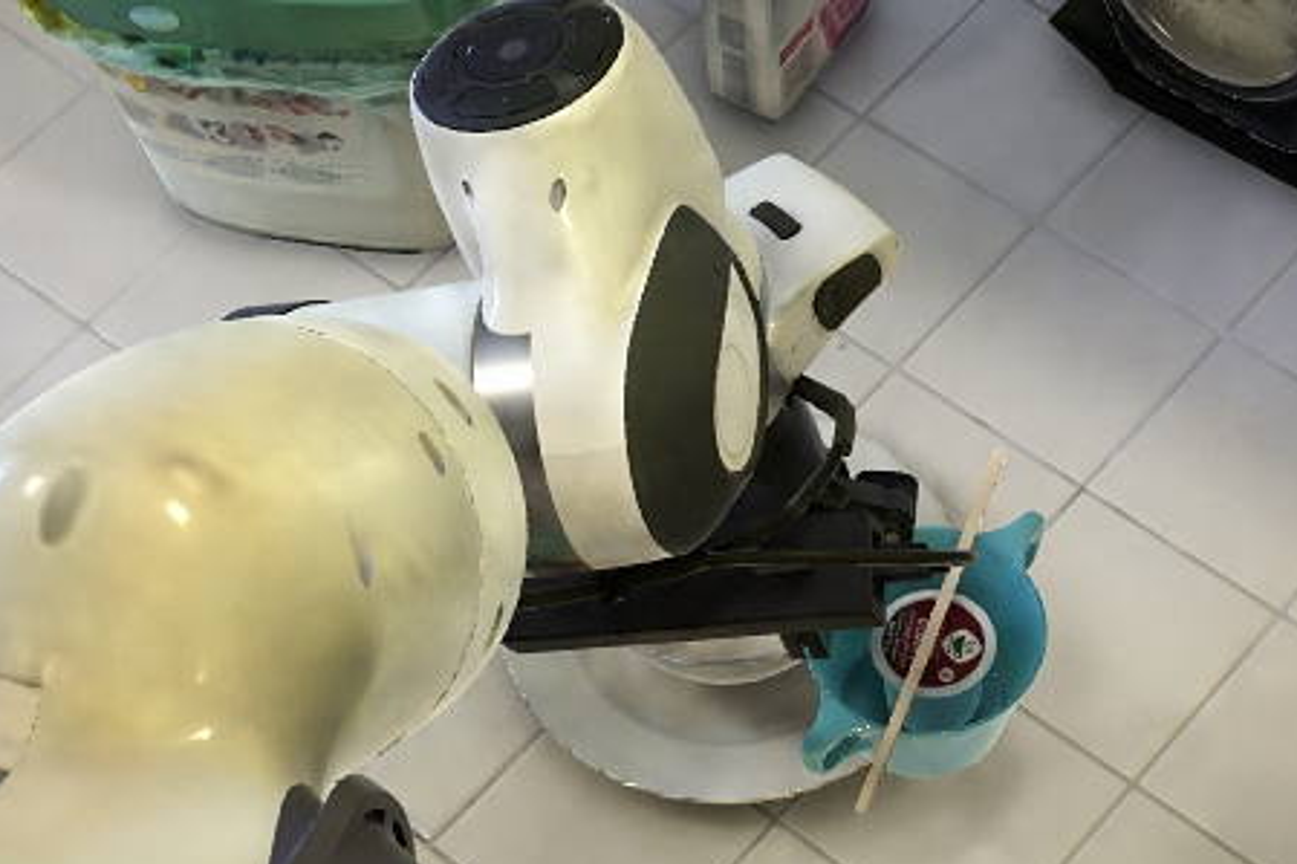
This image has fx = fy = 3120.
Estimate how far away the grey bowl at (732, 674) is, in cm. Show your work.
Real span ≈ 6.1 cm
Edges: (647, 660), (788, 668)
Span in pixels = √((788 − 647)² + (668 − 660)²) = 141 px
Depth = focal length × real span / span in pixels = 3120 × 6.1 / 141 = 135.0 cm
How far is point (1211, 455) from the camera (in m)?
1.456
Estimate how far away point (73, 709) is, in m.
0.627
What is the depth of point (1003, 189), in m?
1.550
